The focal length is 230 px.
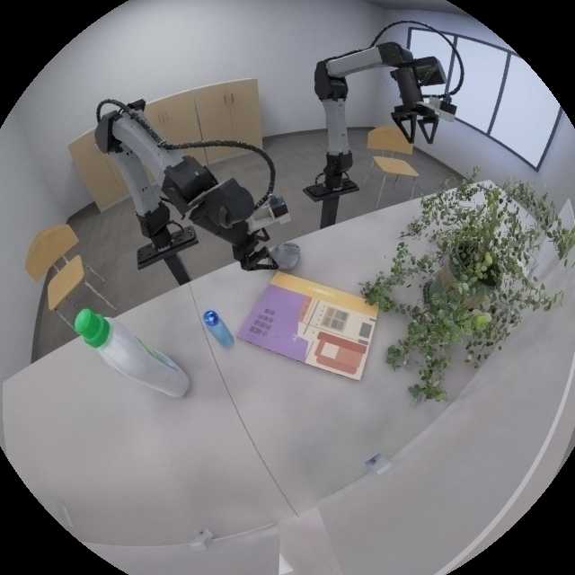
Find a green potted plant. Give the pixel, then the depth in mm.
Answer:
(464, 278), 318 mm

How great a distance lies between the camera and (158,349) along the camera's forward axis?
1.456 feet

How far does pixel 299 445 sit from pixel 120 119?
2.225 feet

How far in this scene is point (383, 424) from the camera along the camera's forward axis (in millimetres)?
349

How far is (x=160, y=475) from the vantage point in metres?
0.283

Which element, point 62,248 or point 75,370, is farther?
point 62,248

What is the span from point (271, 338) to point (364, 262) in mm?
315

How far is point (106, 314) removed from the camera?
4.304 feet

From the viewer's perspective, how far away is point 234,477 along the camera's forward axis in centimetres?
29.8

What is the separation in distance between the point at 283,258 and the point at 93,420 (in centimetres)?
62.7

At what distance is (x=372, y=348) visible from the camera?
442mm

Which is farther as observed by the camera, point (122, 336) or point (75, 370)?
point (75, 370)

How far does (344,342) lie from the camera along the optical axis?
445 millimetres

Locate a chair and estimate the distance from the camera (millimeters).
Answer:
(382,139), 1677 millimeters

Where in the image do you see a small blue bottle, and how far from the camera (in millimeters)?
(225,334), 398 millimeters

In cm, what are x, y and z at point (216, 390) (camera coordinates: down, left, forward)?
(20.1, 13.8, 39.7)

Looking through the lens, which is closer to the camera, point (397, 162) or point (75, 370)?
point (75, 370)

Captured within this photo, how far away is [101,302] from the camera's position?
1.376 meters

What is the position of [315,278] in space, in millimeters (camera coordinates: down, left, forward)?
(-23, -69, 549)

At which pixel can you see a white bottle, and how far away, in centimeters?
[163, 373], 30.3 centimeters

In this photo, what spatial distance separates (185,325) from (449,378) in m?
0.613
